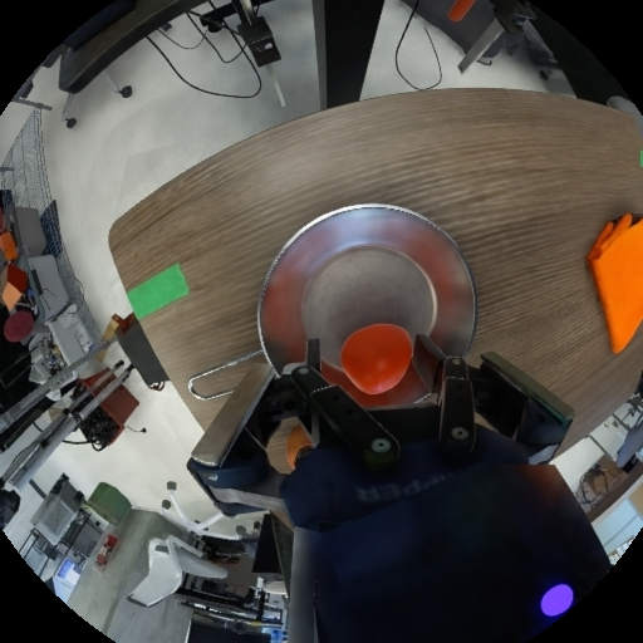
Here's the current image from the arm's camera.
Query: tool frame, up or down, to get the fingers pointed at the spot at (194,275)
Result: Move up.
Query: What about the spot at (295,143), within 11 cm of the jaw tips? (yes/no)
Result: no
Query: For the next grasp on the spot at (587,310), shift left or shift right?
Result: The spot at (587,310)? right.
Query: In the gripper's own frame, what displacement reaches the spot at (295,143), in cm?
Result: It's 4.5 cm left, 13.1 cm up and 1.3 cm forward.
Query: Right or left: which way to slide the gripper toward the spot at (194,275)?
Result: My answer: left.
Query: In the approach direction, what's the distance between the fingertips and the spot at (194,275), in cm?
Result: 1.4 cm forward.
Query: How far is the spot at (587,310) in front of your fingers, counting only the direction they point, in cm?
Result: Around 0.6 cm to go.
